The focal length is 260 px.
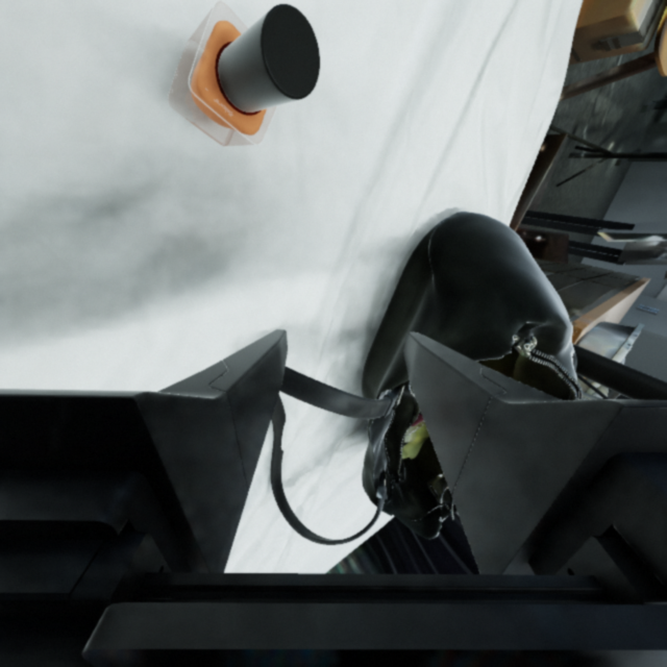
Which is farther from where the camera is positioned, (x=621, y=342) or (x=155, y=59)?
(x=621, y=342)

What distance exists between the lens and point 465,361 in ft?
0.256

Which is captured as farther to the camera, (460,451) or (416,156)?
(416,156)

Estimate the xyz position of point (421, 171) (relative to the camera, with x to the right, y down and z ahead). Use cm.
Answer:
(7.3, -13.4, 21.5)

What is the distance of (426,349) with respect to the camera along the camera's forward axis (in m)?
0.088

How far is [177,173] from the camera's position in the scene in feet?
0.407

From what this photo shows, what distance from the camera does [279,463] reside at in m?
0.278

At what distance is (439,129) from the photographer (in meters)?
0.207

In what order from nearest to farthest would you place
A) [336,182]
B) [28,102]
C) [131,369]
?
[28,102]
[131,369]
[336,182]

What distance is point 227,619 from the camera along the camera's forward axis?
25 mm

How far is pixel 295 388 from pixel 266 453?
15.4cm

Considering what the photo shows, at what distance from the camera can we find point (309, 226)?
175 mm

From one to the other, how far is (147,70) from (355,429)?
1.209 feet

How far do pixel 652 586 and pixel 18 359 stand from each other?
0.208m

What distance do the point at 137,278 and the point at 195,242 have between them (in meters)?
0.034

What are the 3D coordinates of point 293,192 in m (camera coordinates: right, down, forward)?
(-0.025, -0.087, 0.160)

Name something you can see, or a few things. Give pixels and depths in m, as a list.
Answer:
- light orange nail polish [210, 102]: 0.087 m

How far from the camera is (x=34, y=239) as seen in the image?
4.19 inches
